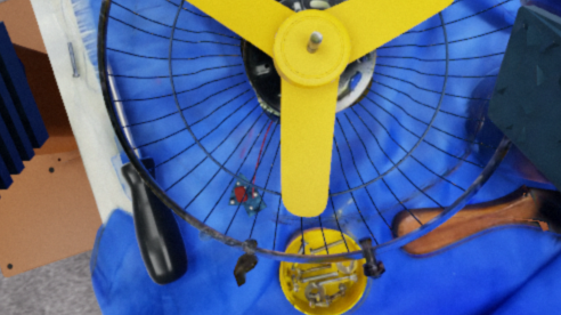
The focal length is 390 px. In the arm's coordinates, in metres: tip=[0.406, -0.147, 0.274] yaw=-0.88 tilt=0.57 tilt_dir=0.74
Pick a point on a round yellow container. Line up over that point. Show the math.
Round yellow container: at (295, 300)
Where the gripper would land: (274, 115)
Offset right in the picture ~ 0.012 m
Offset up in the picture ~ -0.160 m
Picture right, in the arm's axes = (cos(yaw), sin(yaw)) = (cos(-0.88), sin(-0.88)) = (0.637, -0.771)
Picture up, in the arm's axes = (-sin(yaw), cos(yaw)) = (0.771, 0.637)
Move = offset right * picture right + offset up * picture up = 0.012 * (0.637, -0.771) + (-0.160) * (0.771, 0.637) = (-0.116, -0.111) m
Target = tip + move = (0.406, -0.147) + (-0.116, -0.111) = (0.290, -0.258) m
Length of the move = sqrt((-0.116)**2 + (-0.111)**2) = 0.161 m
Lined up before the move (within 0.02 m)? 0.161 >= 0.02, so no
